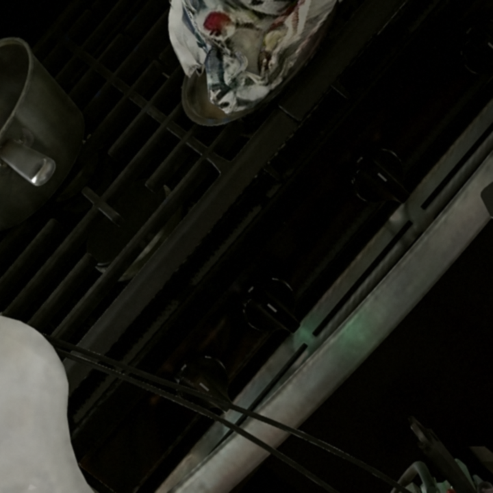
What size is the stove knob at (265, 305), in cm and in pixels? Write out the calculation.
Actual size ~ 5.2 cm
Endpoints: (239, 311), (295, 300)
Size in pixels = sqrt((295 - 239)**2 + (311 - 300)**2) = 57 px
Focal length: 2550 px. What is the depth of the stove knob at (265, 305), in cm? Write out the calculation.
Distance from the camera = focal length * actual size / size in pixels = 2550 * 5.2 / 57 = 232.6 cm
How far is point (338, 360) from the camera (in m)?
2.369
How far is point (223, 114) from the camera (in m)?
2.401
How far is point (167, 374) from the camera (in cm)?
237.8
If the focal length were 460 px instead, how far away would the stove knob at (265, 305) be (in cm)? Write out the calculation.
Distance from the camera = focal length * actual size / size in pixels = 460 * 5.2 / 57 = 42.0 cm
